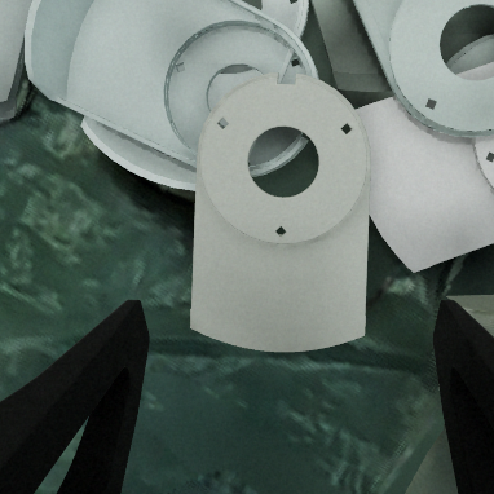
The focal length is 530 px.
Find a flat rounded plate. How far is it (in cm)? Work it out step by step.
Position in the image: (230, 305)
Edge pixels: (276, 351), (286, 84)
Size in pixels = sqrt((286 - 276)^2 + (351 - 84)^2) = 267 px
Actual size: about 8.5 cm
Distance = focal length * actual size / size in pixels = 530 * 8.5 / 267 = 16.9 cm
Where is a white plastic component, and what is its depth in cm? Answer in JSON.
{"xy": [117, 70], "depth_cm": 17.3}
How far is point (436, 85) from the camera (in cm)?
15.5
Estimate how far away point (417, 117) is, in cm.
16.0
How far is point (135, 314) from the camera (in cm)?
11.6
